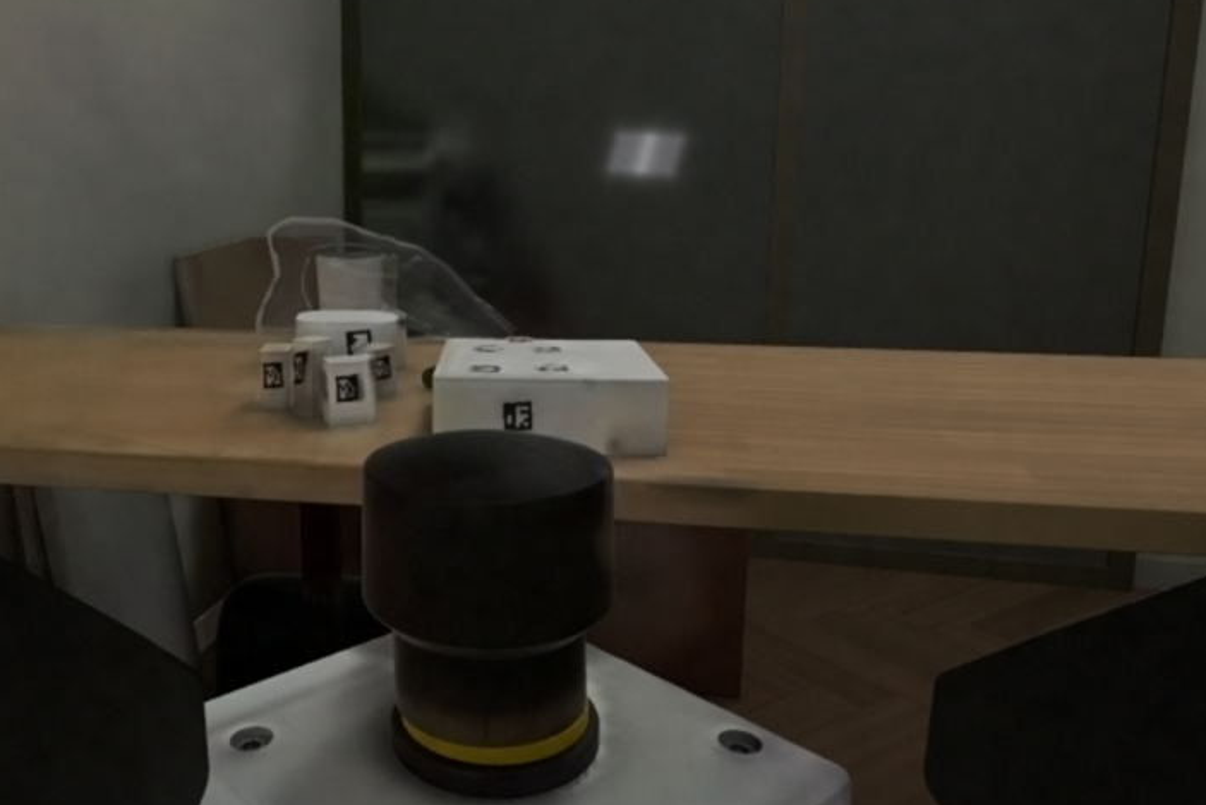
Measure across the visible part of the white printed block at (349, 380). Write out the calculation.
Physical span ≈ 5.3 cm
Opposite edges: (348, 355), (351, 423)
Span in the image = √((351 − 348)² + (423 − 355)²) = 68 px
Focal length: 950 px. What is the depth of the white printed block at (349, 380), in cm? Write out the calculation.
Depth = focal length × physical span ÷ span in the image = 950 × 5.3 ÷ 68 = 74.0 cm
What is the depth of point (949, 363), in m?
1.01
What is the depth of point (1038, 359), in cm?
103.1
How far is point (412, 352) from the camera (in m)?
1.05
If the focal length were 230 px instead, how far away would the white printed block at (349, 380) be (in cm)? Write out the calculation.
Depth = focal length × physical span ÷ span in the image = 230 × 5.3 ÷ 68 = 17.9 cm
